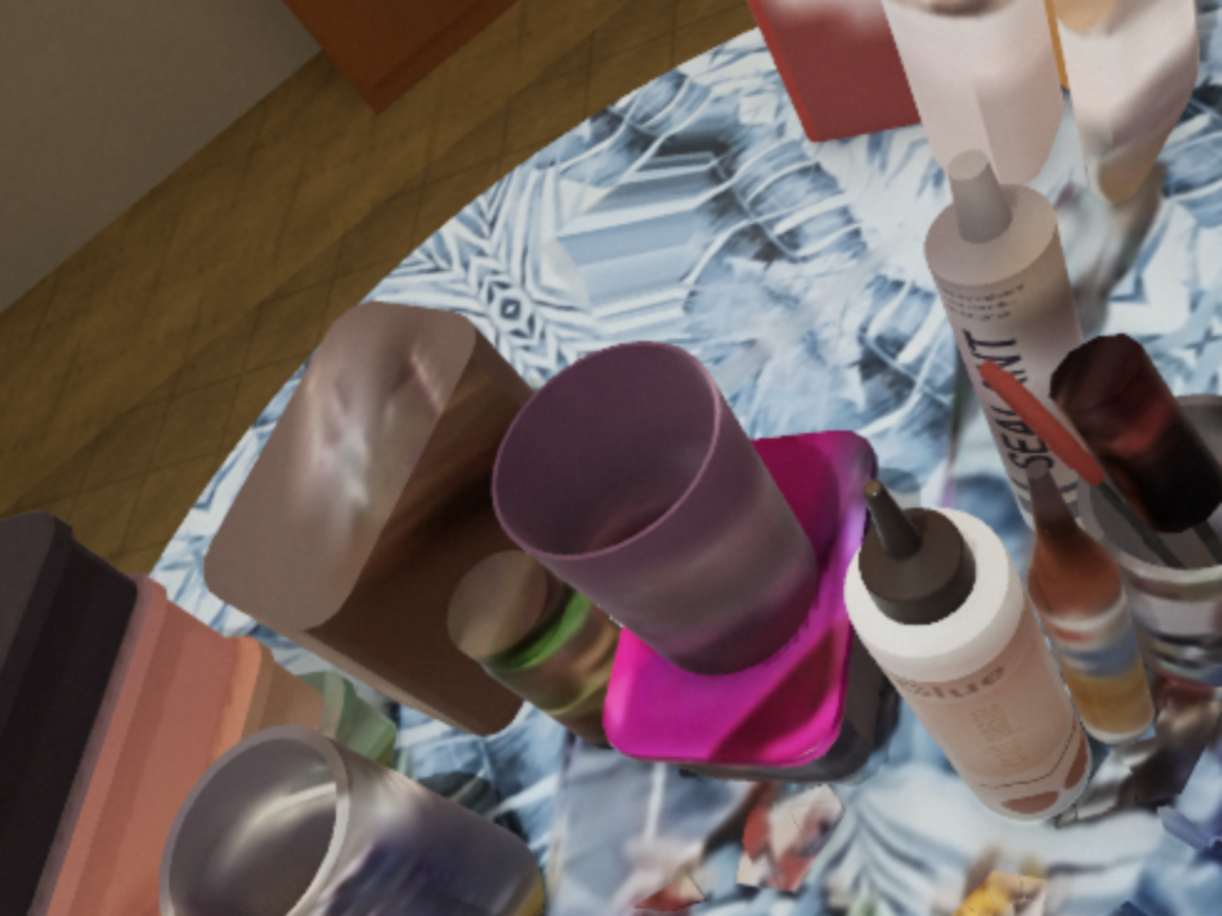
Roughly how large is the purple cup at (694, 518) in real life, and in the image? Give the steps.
Real size ≈ 15.2 cm
Edge pixels: (532, 393), (810, 608)
Apparent size = √((810 − 532)² + (608 − 393)²) = 351 px
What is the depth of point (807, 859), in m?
0.527
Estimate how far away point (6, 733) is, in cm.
44.8
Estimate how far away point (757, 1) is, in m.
0.683
